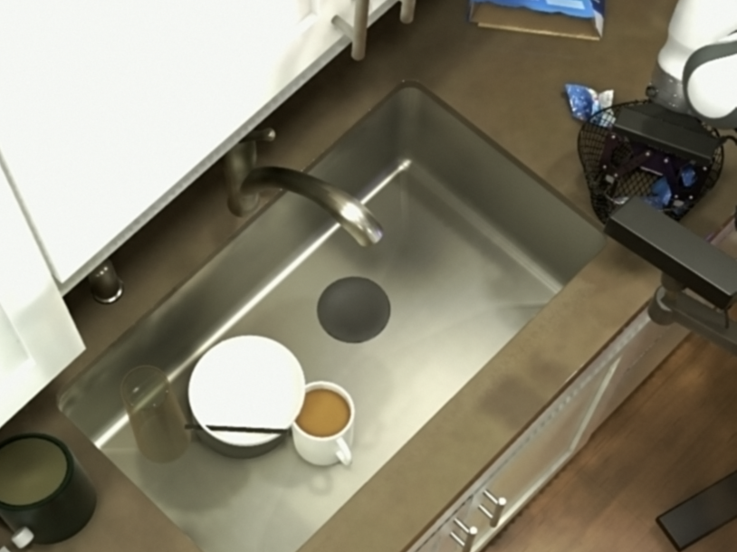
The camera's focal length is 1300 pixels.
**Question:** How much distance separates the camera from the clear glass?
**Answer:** 1.75 metres

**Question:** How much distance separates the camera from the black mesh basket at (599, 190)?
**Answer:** 1.69 metres

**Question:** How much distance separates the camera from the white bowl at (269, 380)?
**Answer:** 1.85 metres

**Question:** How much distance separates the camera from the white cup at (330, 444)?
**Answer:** 1.83 metres

